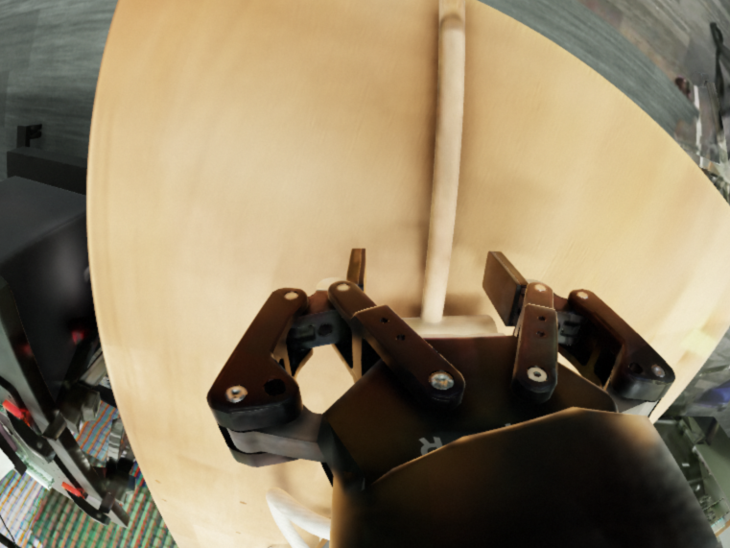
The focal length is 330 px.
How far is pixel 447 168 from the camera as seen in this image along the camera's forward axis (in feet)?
0.469

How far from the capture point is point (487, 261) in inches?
6.37

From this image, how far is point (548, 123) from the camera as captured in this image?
0.144 meters

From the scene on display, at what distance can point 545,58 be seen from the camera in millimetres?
128

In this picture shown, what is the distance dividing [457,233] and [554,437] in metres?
0.146

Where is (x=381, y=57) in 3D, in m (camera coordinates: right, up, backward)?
(0.008, 0.102, -0.134)

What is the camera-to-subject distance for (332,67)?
0.136m

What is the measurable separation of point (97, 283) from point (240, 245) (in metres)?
0.132

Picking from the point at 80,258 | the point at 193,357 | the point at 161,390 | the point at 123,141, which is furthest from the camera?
the point at 80,258

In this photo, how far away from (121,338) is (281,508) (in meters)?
0.189

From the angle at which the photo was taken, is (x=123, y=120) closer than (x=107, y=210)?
Yes

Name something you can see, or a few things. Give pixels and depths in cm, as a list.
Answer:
- wooden mallet (456, 7): 11.2 cm
- white rope (287, 512): 21.5 cm

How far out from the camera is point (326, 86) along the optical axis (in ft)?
0.461

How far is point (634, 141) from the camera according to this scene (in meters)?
0.142

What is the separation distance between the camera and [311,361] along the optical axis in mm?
216

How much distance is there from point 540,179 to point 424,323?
101 millimetres

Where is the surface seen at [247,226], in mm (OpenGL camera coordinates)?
(-64, 26, -174)

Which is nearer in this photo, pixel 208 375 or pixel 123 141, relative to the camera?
pixel 123 141
